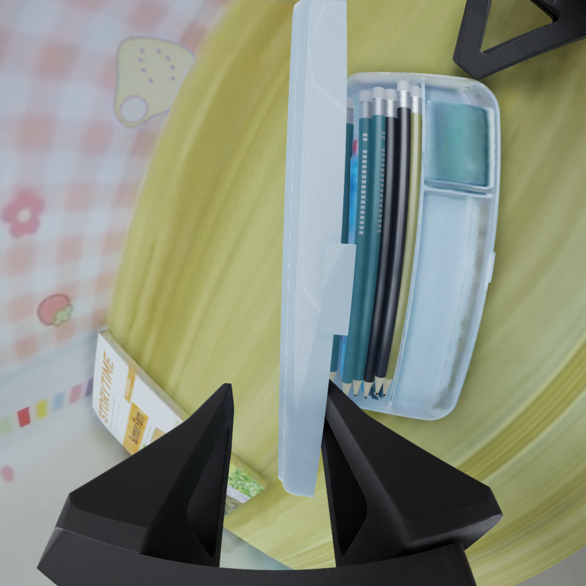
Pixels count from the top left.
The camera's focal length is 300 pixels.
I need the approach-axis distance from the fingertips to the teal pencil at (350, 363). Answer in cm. 5.7 centimeters
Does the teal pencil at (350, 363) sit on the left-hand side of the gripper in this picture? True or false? False
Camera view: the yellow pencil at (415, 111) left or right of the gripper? Right
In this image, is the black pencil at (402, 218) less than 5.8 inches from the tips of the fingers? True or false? True
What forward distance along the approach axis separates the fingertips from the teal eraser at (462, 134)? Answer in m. 0.057 meters
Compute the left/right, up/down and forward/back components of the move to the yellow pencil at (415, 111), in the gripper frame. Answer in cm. Right: 7.4 centimeters, up: 11.3 centimeters, forward: 7.1 centimeters
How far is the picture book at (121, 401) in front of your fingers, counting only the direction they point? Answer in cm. 15.2 centimeters
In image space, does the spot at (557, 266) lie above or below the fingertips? Above
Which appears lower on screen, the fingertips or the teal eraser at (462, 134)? The fingertips
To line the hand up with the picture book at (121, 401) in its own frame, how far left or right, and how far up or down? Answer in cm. Left: 19.4 centimeters, down: 16.6 centimeters
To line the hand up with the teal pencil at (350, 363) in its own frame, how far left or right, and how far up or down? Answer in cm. Right: 4.3 centimeters, down: 3.1 centimeters
